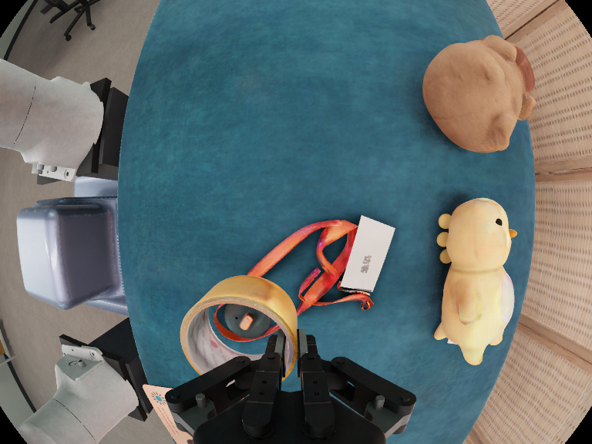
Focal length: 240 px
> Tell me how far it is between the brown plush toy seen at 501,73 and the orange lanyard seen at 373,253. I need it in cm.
Approx. 25 cm
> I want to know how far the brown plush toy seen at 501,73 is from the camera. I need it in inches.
Approx. 6 in
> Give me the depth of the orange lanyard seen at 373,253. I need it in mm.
Approx. 278 mm
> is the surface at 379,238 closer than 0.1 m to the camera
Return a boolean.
False
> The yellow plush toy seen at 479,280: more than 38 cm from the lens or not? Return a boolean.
False
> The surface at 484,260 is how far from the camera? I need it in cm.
Approx. 20 cm
